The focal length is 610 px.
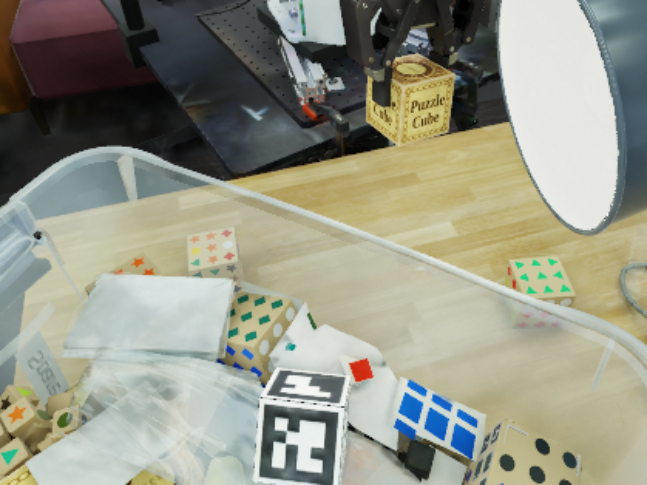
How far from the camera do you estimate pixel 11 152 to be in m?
2.156

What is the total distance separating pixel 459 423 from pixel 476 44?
854mm

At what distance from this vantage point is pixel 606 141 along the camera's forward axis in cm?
37.8

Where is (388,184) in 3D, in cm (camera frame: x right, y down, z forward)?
(9.3, -8.5, 85.7)

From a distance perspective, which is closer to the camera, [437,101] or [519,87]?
[519,87]

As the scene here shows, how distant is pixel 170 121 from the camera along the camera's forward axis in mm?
2237

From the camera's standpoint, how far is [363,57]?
1.614 ft

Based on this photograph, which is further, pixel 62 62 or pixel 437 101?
pixel 62 62

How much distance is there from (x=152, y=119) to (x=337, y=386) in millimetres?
2015

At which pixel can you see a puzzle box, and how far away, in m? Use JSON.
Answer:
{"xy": [425, 81], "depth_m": 0.520}

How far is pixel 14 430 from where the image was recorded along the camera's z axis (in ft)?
1.408

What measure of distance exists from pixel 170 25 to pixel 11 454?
0.980 meters

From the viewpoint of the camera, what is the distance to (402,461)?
1.472ft

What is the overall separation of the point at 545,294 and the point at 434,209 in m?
0.218

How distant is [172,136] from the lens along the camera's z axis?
6.728 feet

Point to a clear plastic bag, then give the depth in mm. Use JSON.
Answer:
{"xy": [215, 456], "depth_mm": 422}

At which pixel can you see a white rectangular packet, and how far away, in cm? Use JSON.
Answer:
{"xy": [196, 305], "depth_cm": 48.8}

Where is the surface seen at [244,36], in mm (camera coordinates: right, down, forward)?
(-151, -398, 1134)

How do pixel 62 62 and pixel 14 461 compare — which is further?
pixel 62 62

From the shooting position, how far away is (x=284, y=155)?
90.6 centimetres
